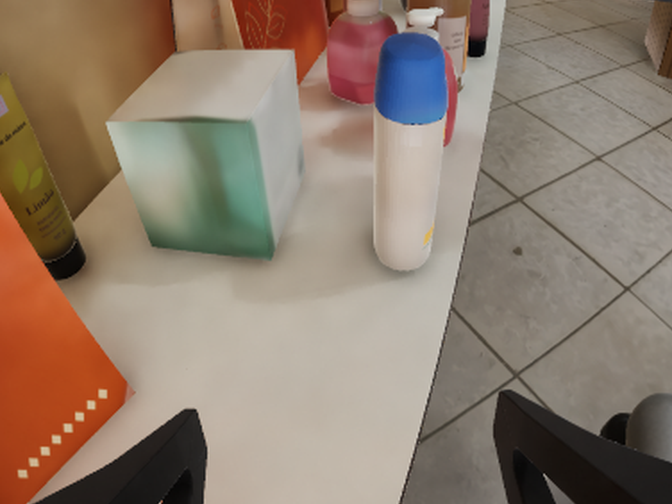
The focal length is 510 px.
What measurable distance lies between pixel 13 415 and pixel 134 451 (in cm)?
16.9

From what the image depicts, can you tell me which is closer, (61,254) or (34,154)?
(34,154)

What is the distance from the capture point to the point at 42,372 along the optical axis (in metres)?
0.209

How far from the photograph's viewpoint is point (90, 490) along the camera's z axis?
67 millimetres

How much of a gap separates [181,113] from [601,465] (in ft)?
0.849

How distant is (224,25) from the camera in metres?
0.379

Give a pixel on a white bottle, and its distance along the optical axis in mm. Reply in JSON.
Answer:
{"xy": [395, 195], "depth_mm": 268}

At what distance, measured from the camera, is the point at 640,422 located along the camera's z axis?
1.598 ft

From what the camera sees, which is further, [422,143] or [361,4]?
[361,4]

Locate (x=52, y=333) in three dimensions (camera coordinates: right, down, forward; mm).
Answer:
(-133, 38, 210)

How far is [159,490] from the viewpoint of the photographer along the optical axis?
3.26 inches

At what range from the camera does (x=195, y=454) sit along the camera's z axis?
10.6 cm

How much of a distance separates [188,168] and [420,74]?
0.462 ft

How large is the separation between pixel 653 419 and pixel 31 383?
0.585 meters

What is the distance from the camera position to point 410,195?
266 mm

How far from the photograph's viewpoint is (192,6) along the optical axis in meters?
0.367

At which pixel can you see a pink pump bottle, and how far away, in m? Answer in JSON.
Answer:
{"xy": [363, 43], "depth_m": 0.408}

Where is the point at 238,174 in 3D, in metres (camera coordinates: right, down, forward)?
(-0.054, -0.043, 0.276)

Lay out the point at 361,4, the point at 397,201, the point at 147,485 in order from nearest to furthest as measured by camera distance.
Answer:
the point at 147,485 < the point at 397,201 < the point at 361,4
